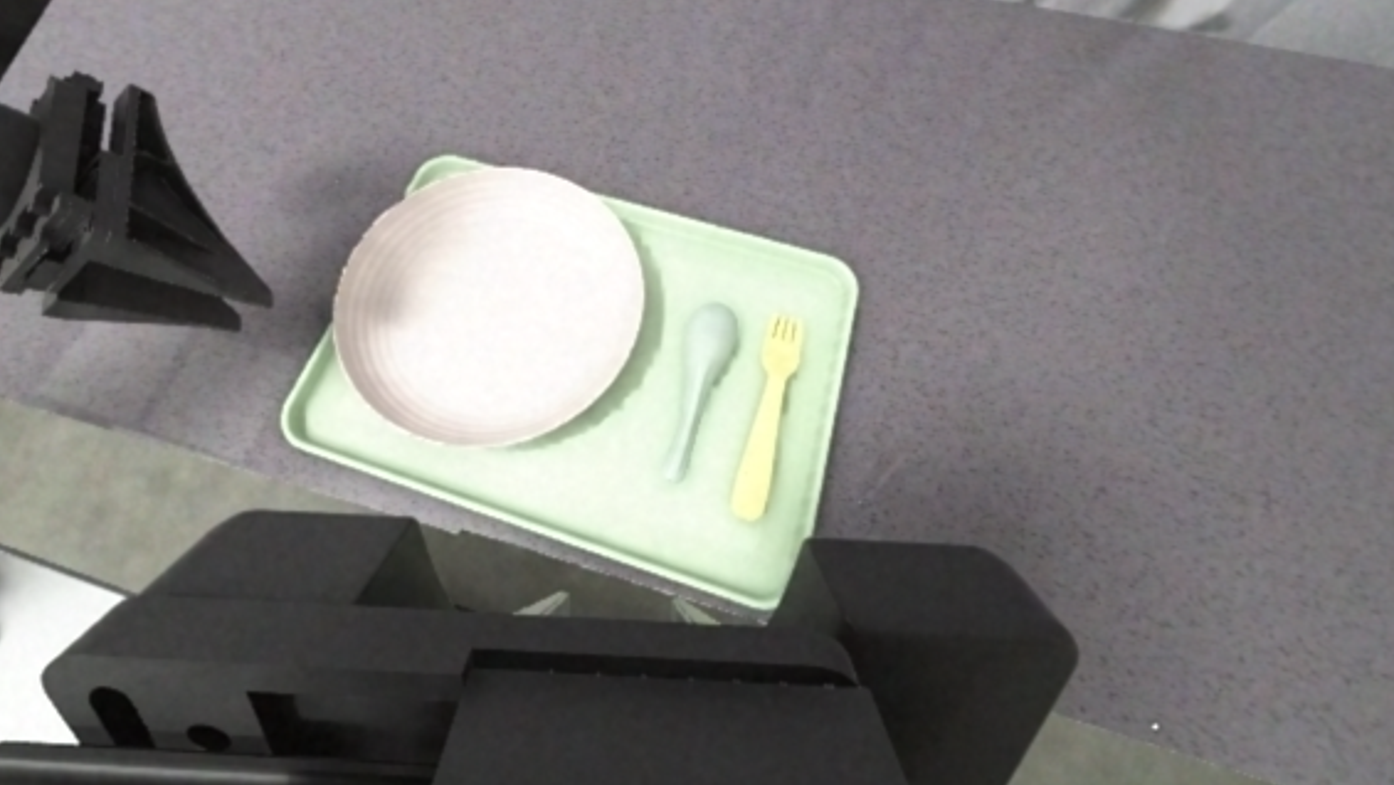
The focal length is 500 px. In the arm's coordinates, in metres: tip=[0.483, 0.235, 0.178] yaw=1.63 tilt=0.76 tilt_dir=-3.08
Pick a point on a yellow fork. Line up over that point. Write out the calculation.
Yellow fork: at (758, 465)
Where the gripper would land: (626, 569)
Error right in the picture ~ 0.085 m
Error up in the picture ~ 0.069 m
Picture right, in the arm's axes = (cos(yaw), sin(yaw)) = (cos(1.63), sin(1.63)) = (-0.059, 0.998)
Picture up, in the arm's axes = (-sin(yaw), cos(yaw)) = (-0.998, -0.059)
Move = error right * picture right + error up * picture up = 0.085 * (-0.059, 0.998) + 0.069 * (-0.998, -0.059) = (-0.074, 0.081) m
New position = tip + move = (0.483, 0.235) + (-0.074, 0.081) = (0.409, 0.316) m
Length of the move = sqrt((-0.074)**2 + 0.081**2) = 0.110 m
Already lined up (within 0.02 m)? 0.110 >= 0.02, so no
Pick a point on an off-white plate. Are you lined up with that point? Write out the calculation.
Off-white plate: at (460, 307)
Where the gripper would land: (626, 569)
Error right in the picture ~ -0.137 m
Error up in the picture ~ 0.179 m
Picture right, in the arm's axes = (cos(yaw), sin(yaw)) = (cos(1.63), sin(1.63)) = (-0.059, 0.998)
Picture up, in the arm's axes = (-sin(yaw), cos(yaw)) = (-0.998, -0.059)
Move = error right * picture right + error up * picture up = -0.137 * (-0.059, 0.998) + 0.179 * (-0.998, -0.059) = (-0.171, -0.147) m
New position = tip + move = (0.483, 0.235) + (-0.171, -0.147) = (0.312, 0.088) m
Length of the move = sqrt((-0.171)**2 + (-0.147)**2) = 0.225 m
Lined up (within 0.02 m)? 0.225 >= 0.02, so no
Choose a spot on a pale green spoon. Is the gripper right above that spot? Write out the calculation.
Pale green spoon: at (706, 351)
Where the gripper would land: (626, 569)
Error right in the picture ~ 0.050 m
Error up in the picture ~ 0.144 m
Picture right, in the arm's axes = (cos(yaw), sin(yaw)) = (cos(1.63), sin(1.63)) = (-0.059, 0.998)
Picture up, in the arm's axes = (-sin(yaw), cos(yaw)) = (-0.998, -0.059)
Move = error right * picture right + error up * picture up = 0.050 * (-0.059, 0.998) + 0.144 * (-0.998, -0.059) = (-0.147, 0.041) m
New position = tip + move = (0.483, 0.235) + (-0.147, 0.041) = (0.336, 0.276) m
Length of the move = sqrt((-0.147)**2 + 0.041**2) = 0.153 m
Lined up (within 0.02 m)? 0.153 >= 0.02, so no
